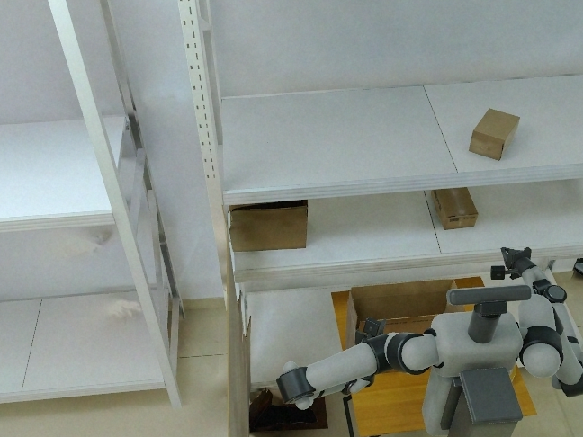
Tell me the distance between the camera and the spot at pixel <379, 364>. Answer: 5.2 ft from the camera.
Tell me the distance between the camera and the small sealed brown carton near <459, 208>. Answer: 7.5 ft from the camera.
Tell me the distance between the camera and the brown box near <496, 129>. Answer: 6.6 ft from the camera.
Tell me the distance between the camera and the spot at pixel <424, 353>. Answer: 4.9 ft from the camera.
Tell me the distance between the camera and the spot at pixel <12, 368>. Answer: 8.9 ft from the camera.
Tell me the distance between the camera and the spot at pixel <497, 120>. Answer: 6.7 ft from the camera.
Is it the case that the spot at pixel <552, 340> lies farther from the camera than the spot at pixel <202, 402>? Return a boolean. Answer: False
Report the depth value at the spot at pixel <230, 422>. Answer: Roughly 5.0 ft from the viewpoint.
